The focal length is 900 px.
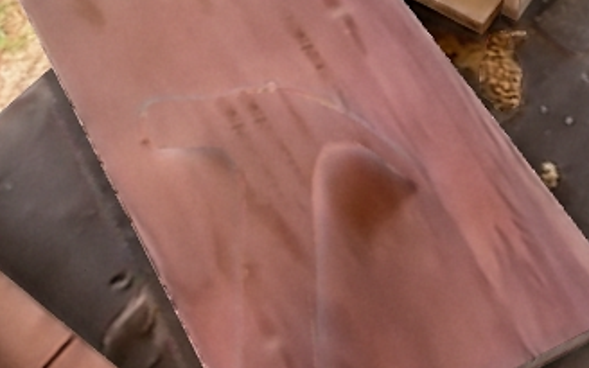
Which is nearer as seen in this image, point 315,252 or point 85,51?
point 315,252

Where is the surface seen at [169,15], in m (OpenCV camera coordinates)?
(-0.069, -0.094, 0.503)

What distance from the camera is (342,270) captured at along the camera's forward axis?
42.6cm

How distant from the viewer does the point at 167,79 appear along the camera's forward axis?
1.580 feet

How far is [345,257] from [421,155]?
0.228 ft

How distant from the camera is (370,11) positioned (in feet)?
1.65

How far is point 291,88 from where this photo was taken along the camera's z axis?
47.7cm

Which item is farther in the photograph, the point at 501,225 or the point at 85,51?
the point at 85,51

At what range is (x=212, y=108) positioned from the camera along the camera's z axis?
0.47 m

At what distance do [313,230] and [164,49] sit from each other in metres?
0.14

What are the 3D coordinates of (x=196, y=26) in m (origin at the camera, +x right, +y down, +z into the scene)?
(-0.054, -0.088, 0.499)

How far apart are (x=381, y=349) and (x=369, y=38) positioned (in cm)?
17.8

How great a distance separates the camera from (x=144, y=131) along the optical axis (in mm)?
466

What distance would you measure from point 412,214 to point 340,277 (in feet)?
0.16

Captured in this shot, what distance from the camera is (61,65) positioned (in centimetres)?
48.7

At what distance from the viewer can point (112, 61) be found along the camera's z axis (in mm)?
488
